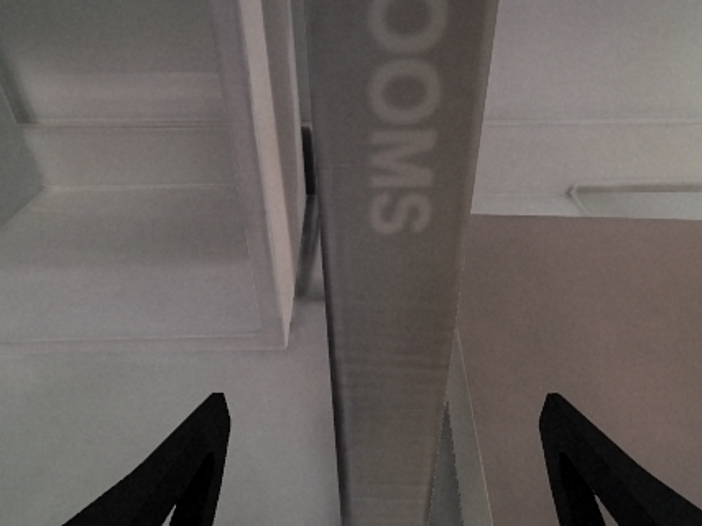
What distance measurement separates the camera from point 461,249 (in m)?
0.127

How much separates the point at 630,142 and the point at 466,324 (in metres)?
0.369

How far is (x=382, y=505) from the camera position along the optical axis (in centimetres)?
20.3

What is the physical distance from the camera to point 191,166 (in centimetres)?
49.3

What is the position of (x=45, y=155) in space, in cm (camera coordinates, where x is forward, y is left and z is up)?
(48.5, 30.4, 10.7)

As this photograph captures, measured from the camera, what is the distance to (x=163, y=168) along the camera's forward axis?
1.619 ft

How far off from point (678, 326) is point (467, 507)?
0.464 feet

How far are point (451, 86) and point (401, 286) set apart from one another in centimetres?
5.6

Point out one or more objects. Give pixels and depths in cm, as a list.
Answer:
- grey book [397, 349]: 15.0 cm

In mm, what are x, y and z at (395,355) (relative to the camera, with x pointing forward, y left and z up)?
(151, -14, -30)

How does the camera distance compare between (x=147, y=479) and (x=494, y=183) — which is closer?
(x=147, y=479)

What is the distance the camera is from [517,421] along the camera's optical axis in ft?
0.624

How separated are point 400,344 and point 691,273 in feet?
0.732

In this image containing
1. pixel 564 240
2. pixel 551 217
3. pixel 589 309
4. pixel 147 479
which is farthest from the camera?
pixel 551 217

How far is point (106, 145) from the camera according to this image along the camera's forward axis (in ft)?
1.572

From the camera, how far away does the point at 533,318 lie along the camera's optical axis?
241mm

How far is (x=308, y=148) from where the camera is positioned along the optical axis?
1.581 ft

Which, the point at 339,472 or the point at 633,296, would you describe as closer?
the point at 339,472
